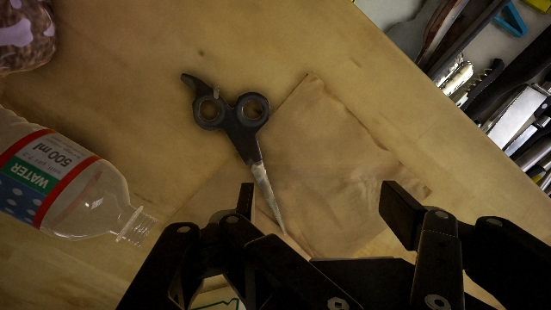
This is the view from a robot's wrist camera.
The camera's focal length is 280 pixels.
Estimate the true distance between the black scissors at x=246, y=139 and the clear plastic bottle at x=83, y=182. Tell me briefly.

Straight line: 12 cm.

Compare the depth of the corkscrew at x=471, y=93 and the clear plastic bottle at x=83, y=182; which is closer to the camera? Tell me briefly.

The clear plastic bottle is in front.

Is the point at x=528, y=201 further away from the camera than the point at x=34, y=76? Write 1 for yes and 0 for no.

1

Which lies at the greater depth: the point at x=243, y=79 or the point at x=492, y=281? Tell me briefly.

The point at x=243, y=79, by depth.

